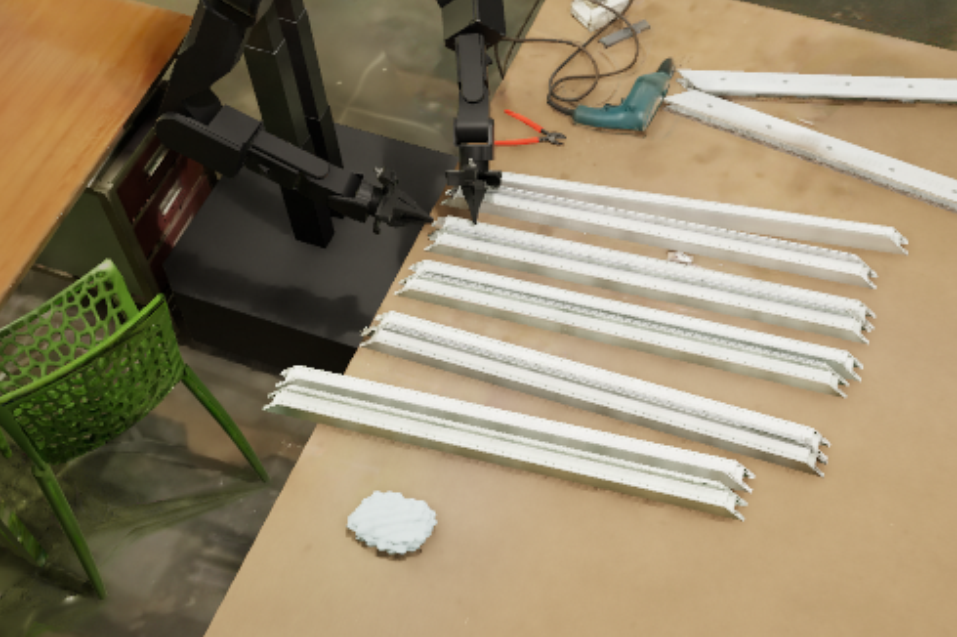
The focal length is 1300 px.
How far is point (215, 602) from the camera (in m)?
2.854
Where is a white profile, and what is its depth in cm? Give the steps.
Position in the image: (672, 419)
Opposite edges: (361, 330), (828, 462)
Span in pixels = √((828 − 361)² + (462 − 330)²) = 485 px
Actual span ≈ 86.1 cm
Depth = focal length × actual span ÷ span in pixels = 1300 × 86.1 ÷ 485 = 230.8 cm
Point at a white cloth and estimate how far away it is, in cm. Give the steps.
Position in the image: (411, 518)
Opposite edges: (357, 508), (429, 536)
Span in pixels = √((429 − 357)² + (536 − 508)²) = 77 px
Actual span ≈ 12.8 cm
Depth = focal length × actual span ÷ span in pixels = 1300 × 12.8 ÷ 77 = 216.1 cm
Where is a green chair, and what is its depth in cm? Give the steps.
Position in the image: (4, 413)
Opposite edges: (33, 475), (191, 369)
Span in pixels = √((191 − 33)² + (475 − 369)²) = 190 px
Actual span ≈ 36.3 cm
Depth = focal length × actual span ÷ span in pixels = 1300 × 36.3 ÷ 190 = 248.4 cm
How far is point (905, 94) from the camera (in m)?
2.699
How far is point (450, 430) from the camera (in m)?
2.232
